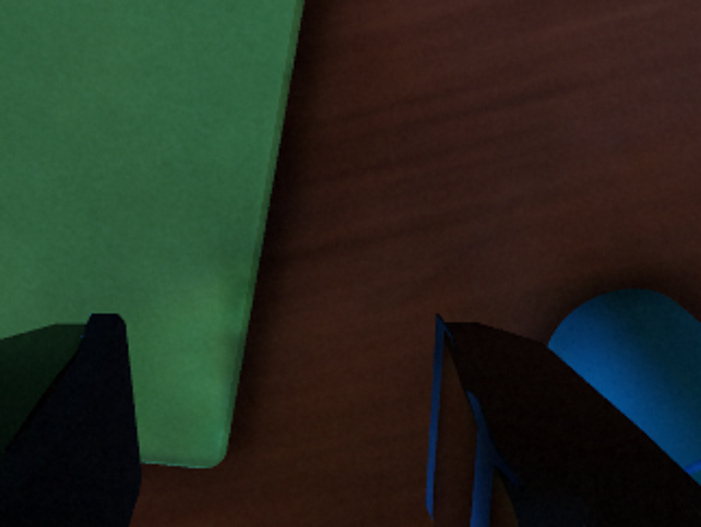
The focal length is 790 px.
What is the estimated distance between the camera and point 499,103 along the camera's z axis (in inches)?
5.36

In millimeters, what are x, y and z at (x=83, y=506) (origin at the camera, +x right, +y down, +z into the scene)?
(-25, 23, 74)

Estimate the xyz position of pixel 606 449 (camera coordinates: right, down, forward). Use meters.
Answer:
(0.021, 0.015, 0.064)

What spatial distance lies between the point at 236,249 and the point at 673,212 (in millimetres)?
80

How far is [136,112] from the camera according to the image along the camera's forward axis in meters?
0.126

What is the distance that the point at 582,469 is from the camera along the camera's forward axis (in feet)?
0.202

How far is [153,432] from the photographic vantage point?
15.5 centimetres

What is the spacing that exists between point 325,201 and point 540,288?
46mm

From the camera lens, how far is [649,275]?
0.506 feet

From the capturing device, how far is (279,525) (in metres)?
0.176

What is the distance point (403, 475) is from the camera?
6.79 inches

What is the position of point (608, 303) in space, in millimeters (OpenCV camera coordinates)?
(48, 8, 149)

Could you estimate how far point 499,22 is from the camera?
0.427 ft

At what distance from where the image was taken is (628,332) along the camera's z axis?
5.47 inches
